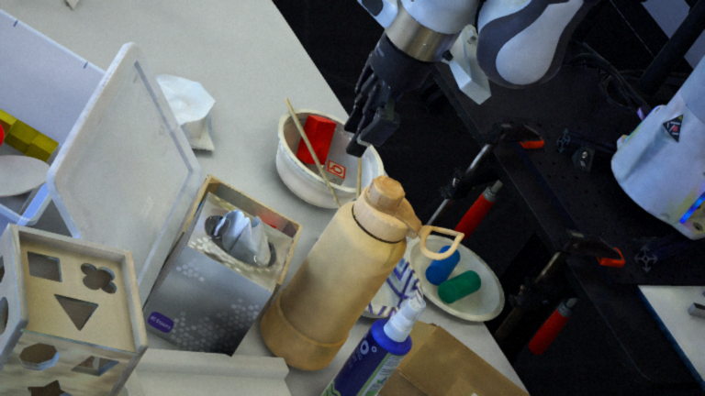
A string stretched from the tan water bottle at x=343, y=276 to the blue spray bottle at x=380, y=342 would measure 0.09 m.
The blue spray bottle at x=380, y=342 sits 2.23 m from the camera.
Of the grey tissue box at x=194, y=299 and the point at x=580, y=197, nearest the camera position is the grey tissue box at x=194, y=299.
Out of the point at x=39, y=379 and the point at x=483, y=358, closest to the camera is the point at x=39, y=379.
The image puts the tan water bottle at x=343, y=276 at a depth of 2.27 m.
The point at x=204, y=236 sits 2.22 m from the camera.
